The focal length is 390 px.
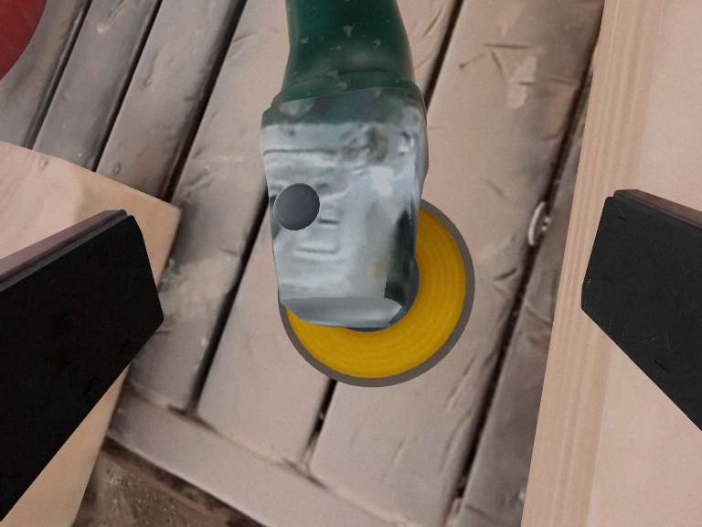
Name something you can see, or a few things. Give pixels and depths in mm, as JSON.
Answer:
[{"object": "green angle grinder", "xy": [342, 260], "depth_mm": 139}]

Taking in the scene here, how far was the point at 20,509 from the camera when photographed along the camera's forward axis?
8.08 inches

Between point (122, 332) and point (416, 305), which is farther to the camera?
point (416, 305)

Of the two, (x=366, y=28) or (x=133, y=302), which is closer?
(x=133, y=302)

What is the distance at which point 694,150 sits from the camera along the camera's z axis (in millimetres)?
113

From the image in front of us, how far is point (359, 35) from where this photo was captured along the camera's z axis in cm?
16.1

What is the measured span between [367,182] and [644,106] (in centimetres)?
9.0

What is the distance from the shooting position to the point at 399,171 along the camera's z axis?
143mm

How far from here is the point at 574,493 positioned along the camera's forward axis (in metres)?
0.121

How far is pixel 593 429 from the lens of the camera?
0.115m

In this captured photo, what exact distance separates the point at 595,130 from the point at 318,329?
161mm

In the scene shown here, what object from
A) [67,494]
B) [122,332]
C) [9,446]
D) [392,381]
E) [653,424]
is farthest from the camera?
[67,494]

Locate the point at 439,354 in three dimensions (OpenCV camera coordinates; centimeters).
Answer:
(4.3, 4.4, 18.9)

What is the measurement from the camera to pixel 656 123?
116mm

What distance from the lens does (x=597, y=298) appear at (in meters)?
0.074

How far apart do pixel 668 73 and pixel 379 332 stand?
14.4 cm

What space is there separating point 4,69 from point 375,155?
362mm

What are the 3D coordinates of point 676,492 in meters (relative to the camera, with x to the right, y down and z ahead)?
(0.086, 0.060, 0.102)
